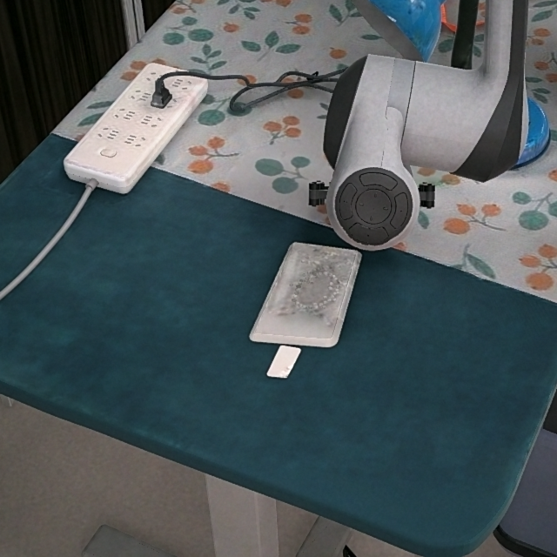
| distance camera to the surface at x=513, y=221 | 1.40 m. |
| the white power strip near x=130, y=136–the surface at x=75, y=250 distance | 0.18 m. |
| measured distance the black power cord near x=327, y=78 to the surface at x=498, y=190 | 0.30 m. |
| the white rectangular slab near x=308, y=300 z-depth | 1.31 m. |
| real distance the surface at x=460, y=82 to the white rectangular slab near x=308, y=300 | 0.34 m. |
| the white power strip near x=130, y=136 camera range | 1.49 m. |
| line length the surface at x=513, y=221 to the surface at x=43, y=197 | 0.57 m. |
